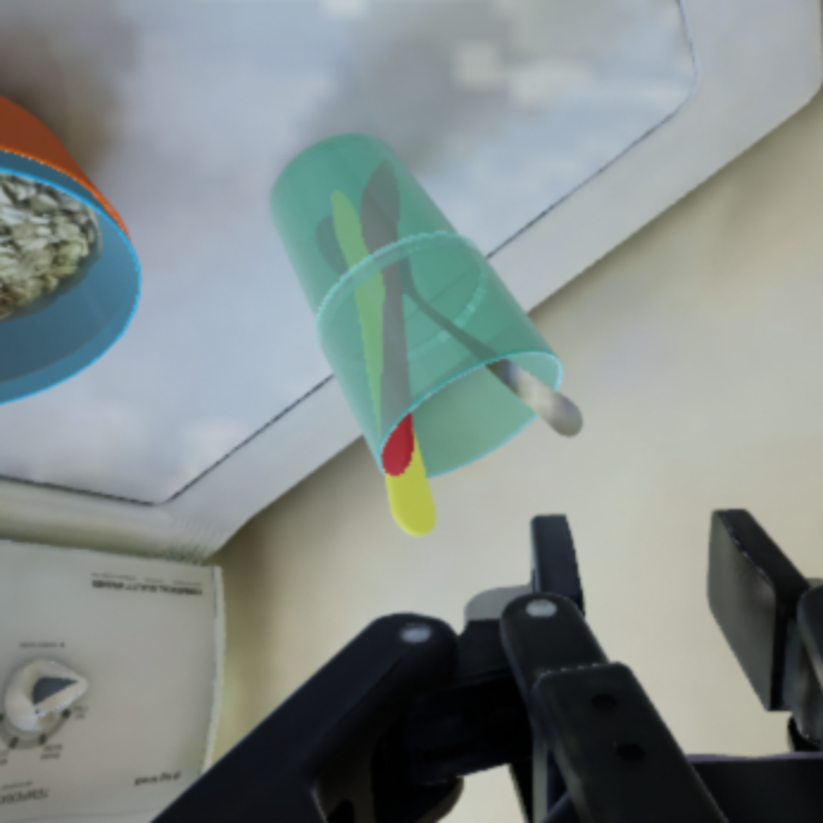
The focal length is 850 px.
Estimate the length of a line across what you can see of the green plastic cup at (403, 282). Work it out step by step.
True size ≈ 15.5 cm
Edges: (330, 136), (489, 454)
Size in pixels = sqrt((489 - 330)^2 + (454 - 136)^2) = 356 px
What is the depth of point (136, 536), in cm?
58.0
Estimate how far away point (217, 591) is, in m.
0.633
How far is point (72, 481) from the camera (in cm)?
50.4
